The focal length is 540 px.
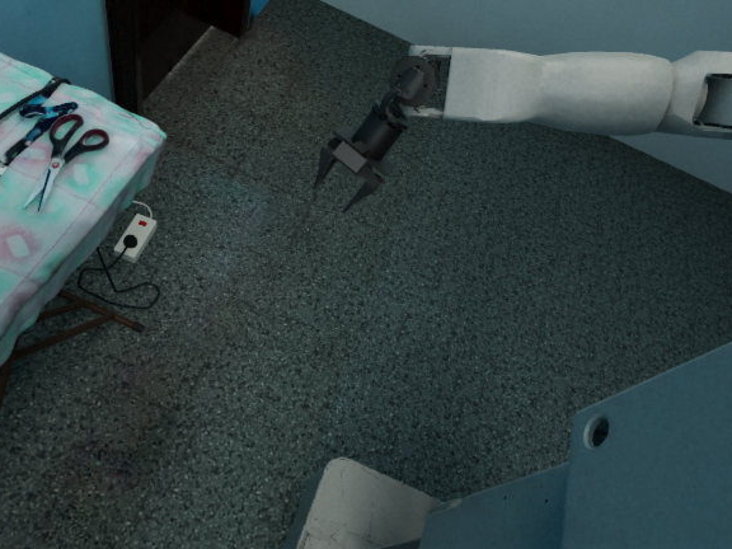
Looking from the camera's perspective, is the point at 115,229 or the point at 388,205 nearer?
the point at 115,229

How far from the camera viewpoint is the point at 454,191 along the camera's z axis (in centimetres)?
228.8

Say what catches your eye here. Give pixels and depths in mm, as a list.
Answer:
- navy blue floral ribbon (34, 108): 849 mm
- scissors (73, 153): 823 mm

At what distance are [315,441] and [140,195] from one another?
1.016m

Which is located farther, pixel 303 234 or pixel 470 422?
pixel 303 234

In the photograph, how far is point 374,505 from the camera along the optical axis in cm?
129.3

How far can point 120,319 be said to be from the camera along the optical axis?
1547mm

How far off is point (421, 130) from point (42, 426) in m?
1.844

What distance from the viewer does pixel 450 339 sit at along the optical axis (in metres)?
1.905

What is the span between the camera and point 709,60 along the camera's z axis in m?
0.701

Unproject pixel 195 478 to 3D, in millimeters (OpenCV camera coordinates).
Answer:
(-460, 549, 1421)

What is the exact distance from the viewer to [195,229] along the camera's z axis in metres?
1.806

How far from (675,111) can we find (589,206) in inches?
74.68

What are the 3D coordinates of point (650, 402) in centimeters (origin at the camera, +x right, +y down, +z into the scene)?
(21.0, 9.5, 41.4)

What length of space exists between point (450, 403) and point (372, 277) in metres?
0.505

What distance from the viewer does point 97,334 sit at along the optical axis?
152.6 cm

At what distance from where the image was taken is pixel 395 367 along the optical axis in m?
1.782
